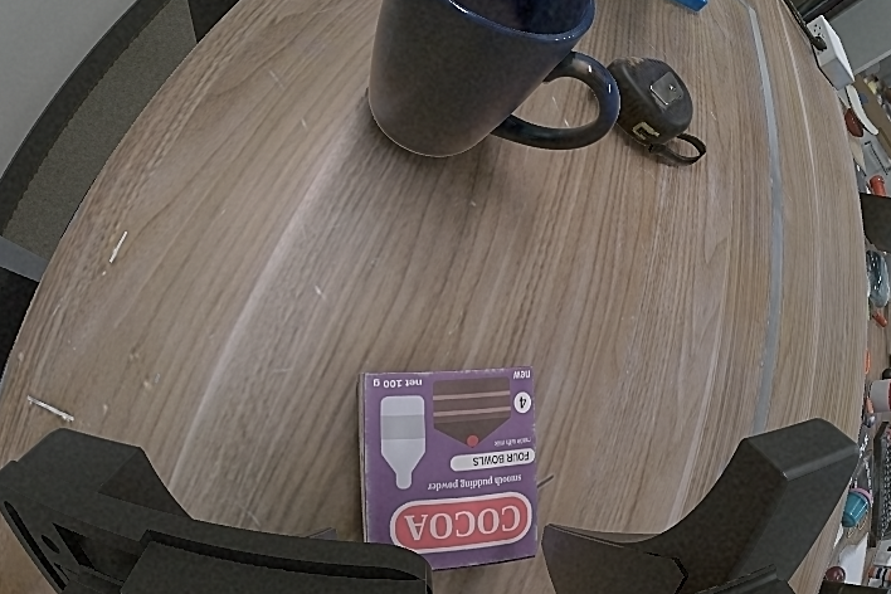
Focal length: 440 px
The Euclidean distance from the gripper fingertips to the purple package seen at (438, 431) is 4.5cm.
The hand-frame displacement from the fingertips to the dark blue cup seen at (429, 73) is 0.2cm left, 16.1cm up and 6.3cm forward.
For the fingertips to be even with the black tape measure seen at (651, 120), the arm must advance 16.0cm.
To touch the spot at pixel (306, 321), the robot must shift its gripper 6.0cm left, 5.6cm up and 7.5cm forward.
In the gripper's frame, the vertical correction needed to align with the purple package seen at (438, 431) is 2.3cm up.
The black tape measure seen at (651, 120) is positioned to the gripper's right.
